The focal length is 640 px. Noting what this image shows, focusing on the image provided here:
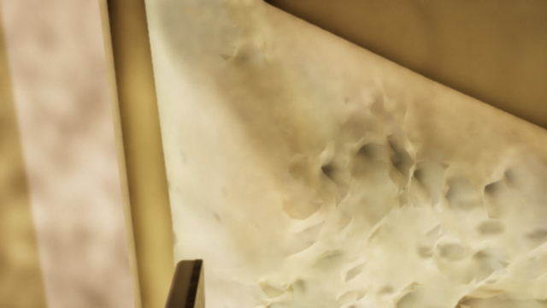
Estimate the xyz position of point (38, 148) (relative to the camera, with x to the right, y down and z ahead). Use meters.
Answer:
(-0.063, -0.002, 0.173)

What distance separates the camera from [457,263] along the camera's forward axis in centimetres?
17.4

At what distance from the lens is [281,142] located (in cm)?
14.7

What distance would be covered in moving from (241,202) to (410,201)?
0.141ft

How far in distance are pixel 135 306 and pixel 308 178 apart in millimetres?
76

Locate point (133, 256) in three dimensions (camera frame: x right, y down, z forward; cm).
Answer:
(-4.1, 3.0, 18.9)

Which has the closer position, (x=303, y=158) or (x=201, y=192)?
(x=303, y=158)

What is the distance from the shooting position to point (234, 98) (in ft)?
0.51

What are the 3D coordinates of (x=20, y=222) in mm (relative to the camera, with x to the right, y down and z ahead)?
(-71, 19, 179)

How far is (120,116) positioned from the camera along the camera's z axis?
7.13 inches

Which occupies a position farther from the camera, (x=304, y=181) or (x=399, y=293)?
(x=399, y=293)

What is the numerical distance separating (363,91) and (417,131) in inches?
0.73

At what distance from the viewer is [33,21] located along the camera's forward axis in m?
0.16

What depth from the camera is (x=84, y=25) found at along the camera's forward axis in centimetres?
16.4

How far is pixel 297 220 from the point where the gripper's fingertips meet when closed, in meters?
0.04

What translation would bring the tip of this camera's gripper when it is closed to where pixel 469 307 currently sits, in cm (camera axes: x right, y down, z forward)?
(3.3, 1.5, 2.5)

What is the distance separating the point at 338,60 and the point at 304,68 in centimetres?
1.1

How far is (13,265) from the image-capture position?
0.18 meters

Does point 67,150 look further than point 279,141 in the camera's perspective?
Yes

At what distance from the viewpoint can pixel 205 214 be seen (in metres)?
0.17

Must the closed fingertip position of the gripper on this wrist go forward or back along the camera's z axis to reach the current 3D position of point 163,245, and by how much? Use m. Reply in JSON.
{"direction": "forward", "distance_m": 0.024}

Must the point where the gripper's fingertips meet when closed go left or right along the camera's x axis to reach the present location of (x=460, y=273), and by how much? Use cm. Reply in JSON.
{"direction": "right", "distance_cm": 2.5}

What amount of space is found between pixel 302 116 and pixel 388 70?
1.40 inches

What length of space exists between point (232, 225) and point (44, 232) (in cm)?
5.8

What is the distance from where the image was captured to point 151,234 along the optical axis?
0.19m
